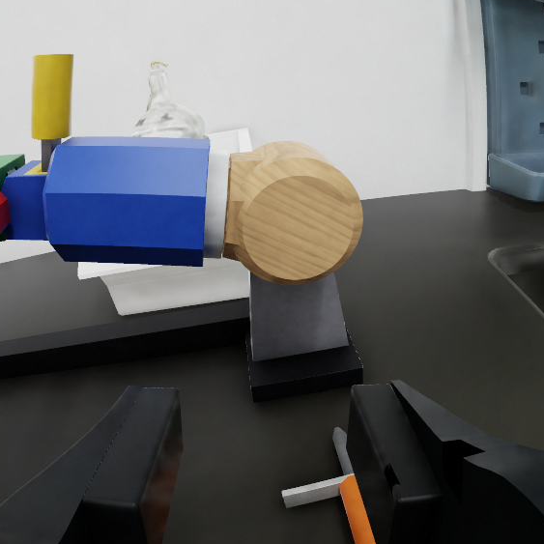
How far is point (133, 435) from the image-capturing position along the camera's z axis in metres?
0.084

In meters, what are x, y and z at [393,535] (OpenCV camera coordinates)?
(0.022, 0.046, 0.067)

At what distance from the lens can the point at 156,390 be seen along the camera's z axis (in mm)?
103

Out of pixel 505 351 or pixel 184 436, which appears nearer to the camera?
pixel 184 436

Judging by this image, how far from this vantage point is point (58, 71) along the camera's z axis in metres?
0.158

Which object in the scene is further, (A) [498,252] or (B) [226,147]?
(B) [226,147]

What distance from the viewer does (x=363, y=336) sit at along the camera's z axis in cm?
31.7

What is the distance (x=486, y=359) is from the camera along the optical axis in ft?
0.900

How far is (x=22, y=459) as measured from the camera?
0.791ft

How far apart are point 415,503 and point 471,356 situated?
243mm

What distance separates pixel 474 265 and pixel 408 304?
0.314ft

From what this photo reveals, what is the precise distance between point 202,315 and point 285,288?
89 mm

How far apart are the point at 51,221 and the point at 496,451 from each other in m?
0.171

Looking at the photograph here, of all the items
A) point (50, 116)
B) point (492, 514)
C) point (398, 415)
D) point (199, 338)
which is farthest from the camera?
point (199, 338)

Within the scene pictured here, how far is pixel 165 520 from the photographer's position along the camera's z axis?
0.266ft

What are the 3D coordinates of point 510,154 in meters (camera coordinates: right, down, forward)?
(0.316, -0.159, 0.522)

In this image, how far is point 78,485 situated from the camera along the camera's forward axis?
0.216 ft
